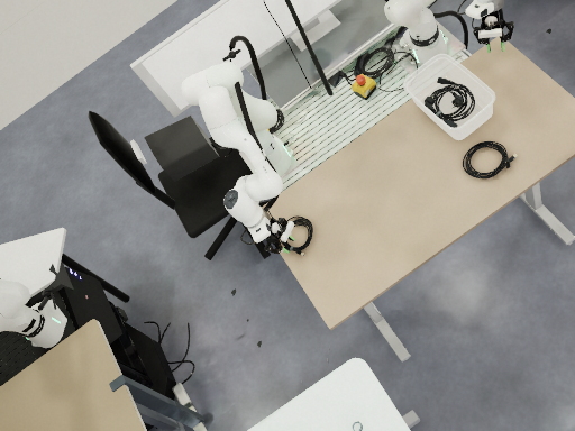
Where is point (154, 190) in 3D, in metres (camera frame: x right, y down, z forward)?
(-0.623, -0.118, 3.387)

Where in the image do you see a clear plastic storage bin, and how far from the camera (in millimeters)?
[430,69], 2797 millimeters

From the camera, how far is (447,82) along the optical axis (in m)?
2.814

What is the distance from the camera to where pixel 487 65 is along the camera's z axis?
2817 millimetres

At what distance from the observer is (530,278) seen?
328.0 cm

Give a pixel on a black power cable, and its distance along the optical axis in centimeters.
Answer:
(461, 104), 275.5 centimeters

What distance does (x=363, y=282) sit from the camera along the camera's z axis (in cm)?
259.5

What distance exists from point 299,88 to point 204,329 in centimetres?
136.0

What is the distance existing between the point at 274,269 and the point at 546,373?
1.412 metres

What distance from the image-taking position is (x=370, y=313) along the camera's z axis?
3279mm

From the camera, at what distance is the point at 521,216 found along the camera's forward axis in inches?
135.13

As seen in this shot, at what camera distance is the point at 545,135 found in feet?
8.527

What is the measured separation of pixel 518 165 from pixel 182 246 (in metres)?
2.061

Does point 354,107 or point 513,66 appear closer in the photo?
point 513,66

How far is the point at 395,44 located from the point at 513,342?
141.3cm

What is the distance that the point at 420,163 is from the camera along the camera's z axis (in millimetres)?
2729

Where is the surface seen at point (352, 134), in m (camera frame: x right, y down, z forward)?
(0.274, -0.345, 3.070)

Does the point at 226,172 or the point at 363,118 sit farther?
the point at 226,172

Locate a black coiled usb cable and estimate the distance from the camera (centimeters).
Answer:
(288,245), 276.3 centimeters

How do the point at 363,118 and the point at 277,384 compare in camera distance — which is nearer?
the point at 363,118
